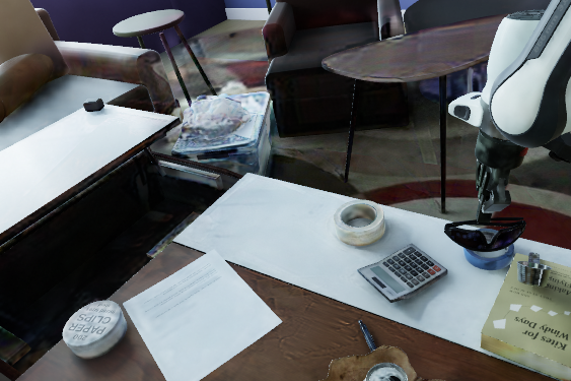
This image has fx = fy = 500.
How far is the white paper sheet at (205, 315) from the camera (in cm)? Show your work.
Physical span ≈ 21.5 cm
Endpoints: (149, 349), (251, 288)
Apparent span = sqrt((251 - 149)^2 + (349 - 288)^2) = 119 px
Distance from the camera = focal length * physical span / apparent span = 500 * 21.5 / 119 = 90.3 cm
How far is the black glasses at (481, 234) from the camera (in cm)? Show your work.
Physical span ≈ 12.5 cm
Endpoints: (446, 234), (521, 234)
Apparent span = 521 - 446 = 75 px
Distance from the camera = focal length * physical span / apparent span = 500 * 12.5 / 75 = 83.3 cm
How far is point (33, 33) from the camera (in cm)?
202.0
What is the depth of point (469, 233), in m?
0.831
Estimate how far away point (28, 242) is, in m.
1.278
